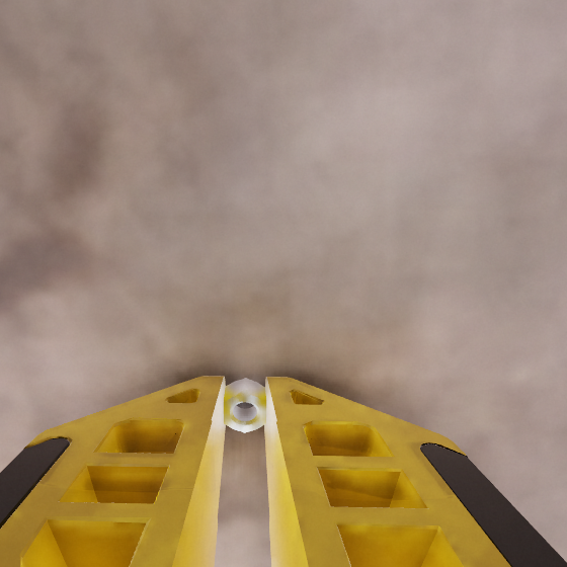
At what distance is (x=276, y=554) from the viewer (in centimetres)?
7.1

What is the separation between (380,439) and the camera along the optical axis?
0.07 m

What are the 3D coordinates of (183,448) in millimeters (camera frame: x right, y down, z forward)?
(-14, 24, 61)

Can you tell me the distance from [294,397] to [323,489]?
0.03 metres

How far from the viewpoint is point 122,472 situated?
2.23 inches

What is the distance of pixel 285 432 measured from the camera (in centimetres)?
6.7

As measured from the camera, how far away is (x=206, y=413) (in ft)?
0.23

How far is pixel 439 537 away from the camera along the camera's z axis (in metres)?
0.05

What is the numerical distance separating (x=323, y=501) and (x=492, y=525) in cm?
1.8

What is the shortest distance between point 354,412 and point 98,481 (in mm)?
41

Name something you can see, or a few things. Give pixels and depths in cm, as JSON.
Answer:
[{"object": "small metal nut", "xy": [253, 389], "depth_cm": 9.0}]

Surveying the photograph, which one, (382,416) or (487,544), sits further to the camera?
(382,416)

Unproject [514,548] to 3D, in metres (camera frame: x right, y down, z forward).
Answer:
(0.023, 0.027, 0.046)

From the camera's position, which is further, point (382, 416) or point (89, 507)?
point (382, 416)

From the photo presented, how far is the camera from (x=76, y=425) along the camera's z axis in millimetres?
65

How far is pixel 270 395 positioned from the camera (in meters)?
0.08
